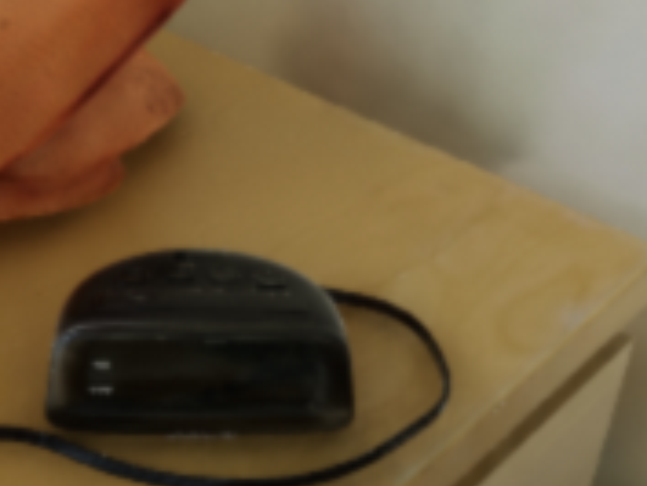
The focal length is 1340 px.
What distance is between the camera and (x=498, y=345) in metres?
0.495

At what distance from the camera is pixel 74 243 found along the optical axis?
1.731 ft

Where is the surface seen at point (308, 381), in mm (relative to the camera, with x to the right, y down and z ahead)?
(-5, 46, 437)

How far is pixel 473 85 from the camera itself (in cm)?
67.3

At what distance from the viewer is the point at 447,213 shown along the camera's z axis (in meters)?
0.568

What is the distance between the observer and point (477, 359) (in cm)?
48.7

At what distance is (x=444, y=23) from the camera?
66.9cm

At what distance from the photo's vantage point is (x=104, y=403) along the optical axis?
1.409 feet

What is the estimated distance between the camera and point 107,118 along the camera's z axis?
56.4 cm

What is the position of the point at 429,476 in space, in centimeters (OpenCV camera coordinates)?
(3.5, 7.8, 44.2)
